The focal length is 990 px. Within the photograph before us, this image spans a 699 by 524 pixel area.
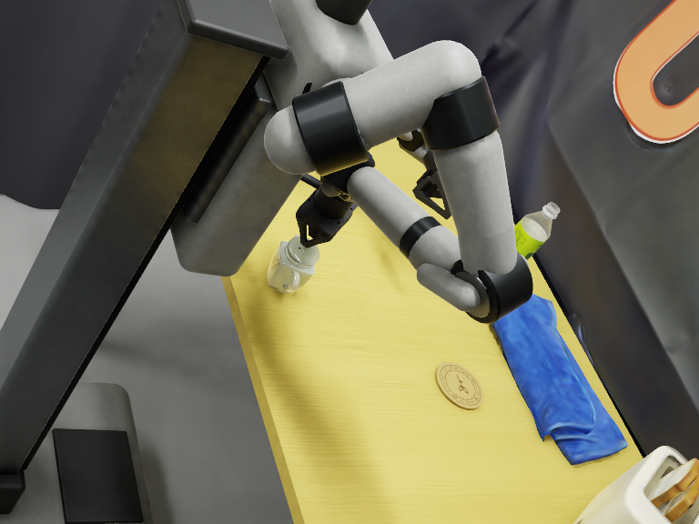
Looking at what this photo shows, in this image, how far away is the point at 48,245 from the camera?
1.398 metres

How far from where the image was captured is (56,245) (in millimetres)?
1370

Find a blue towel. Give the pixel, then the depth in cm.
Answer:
[556, 395], 177.7 cm

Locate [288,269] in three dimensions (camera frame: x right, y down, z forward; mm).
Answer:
(-99, 12, 1601)

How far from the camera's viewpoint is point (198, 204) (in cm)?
129.9

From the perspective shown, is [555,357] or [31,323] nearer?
[31,323]

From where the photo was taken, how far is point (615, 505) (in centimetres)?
149.5

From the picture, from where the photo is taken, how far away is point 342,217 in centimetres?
152.5

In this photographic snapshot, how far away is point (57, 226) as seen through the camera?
1377 millimetres

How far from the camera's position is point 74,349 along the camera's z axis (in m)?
1.469

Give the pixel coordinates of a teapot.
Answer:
(292,274)

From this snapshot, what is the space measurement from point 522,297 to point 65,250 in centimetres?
61.0

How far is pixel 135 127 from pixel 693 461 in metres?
1.001

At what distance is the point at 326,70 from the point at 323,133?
3.70 inches

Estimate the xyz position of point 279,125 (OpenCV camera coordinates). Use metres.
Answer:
(-0.078, -0.153, 1.113)

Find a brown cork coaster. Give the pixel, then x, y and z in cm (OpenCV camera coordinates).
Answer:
[467,387], at (20.5, 21.9, 172.3)

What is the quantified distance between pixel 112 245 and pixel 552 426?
84.1 centimetres

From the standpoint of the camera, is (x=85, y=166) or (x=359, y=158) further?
(x=85, y=166)

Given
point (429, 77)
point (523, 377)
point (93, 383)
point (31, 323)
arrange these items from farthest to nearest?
1. point (93, 383)
2. point (523, 377)
3. point (31, 323)
4. point (429, 77)

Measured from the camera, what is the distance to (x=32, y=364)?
1465 mm
